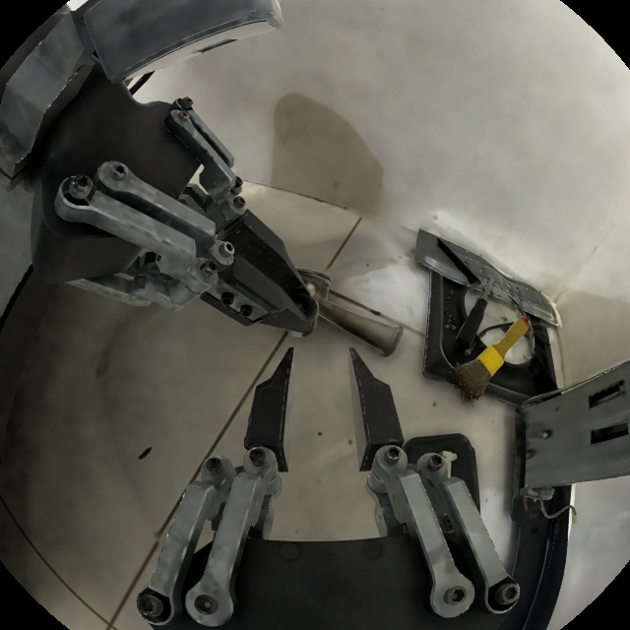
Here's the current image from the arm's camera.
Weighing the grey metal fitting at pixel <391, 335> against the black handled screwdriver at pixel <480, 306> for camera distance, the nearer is the grey metal fitting.
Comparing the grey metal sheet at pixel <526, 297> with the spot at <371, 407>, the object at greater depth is the grey metal sheet at pixel <526, 297>.
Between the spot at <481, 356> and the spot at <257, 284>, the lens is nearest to the spot at <257, 284>.
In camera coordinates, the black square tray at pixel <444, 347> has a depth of 27.2 centimeters.
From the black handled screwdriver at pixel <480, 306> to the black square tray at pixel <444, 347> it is 7.8 centimeters.
